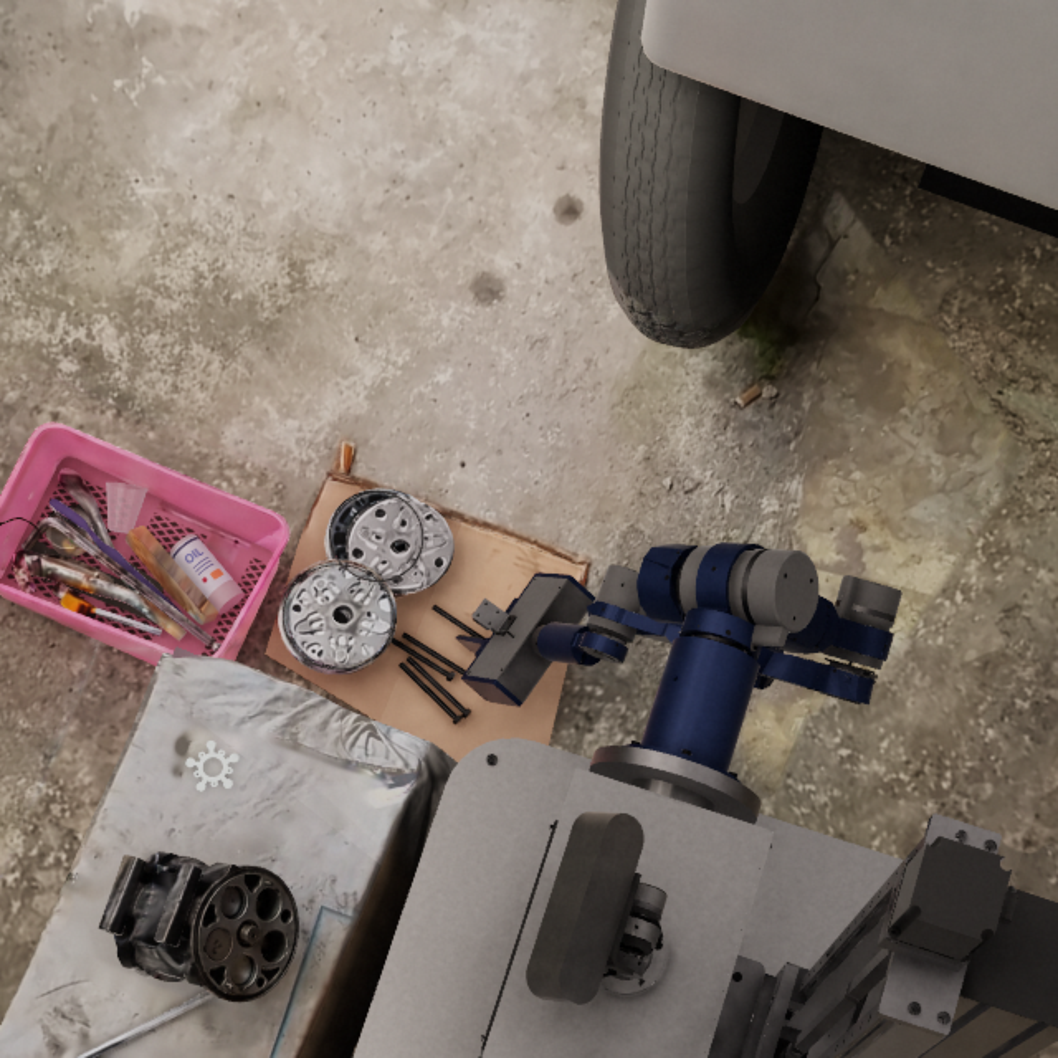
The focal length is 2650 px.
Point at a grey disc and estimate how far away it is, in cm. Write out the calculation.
Position in the image: (386, 521)
Opposite edges: (361, 510), (444, 575)
Apparent size = √((444 − 361)² + (575 − 510)²) = 105 px
Physical size ≈ 12.5 cm
Depth = focal length × physical size / apparent size = 2650 × 12.5 / 105 = 315.5 cm
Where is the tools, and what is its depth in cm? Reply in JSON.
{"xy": [38, 567], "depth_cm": 310.9}
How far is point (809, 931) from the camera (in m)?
2.679
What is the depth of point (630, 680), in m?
3.123
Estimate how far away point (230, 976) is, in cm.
260.2
